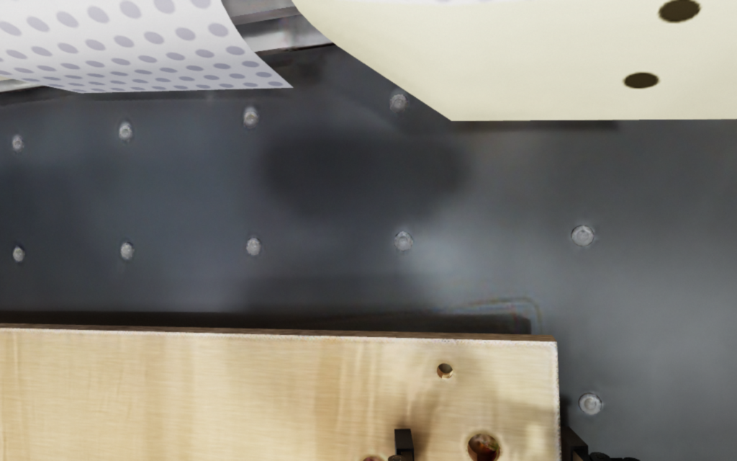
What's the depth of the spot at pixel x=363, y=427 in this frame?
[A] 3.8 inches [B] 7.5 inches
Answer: [B]
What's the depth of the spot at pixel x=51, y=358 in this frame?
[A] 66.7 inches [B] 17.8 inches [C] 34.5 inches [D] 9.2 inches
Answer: [D]
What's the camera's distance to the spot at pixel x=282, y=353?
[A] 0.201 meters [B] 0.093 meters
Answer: [A]
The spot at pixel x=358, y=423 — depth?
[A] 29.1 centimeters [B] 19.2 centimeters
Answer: [B]
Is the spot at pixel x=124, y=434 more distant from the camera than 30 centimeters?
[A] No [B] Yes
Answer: [A]
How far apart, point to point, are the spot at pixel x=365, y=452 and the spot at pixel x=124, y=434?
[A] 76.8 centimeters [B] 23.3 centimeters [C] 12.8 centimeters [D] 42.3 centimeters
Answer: [C]
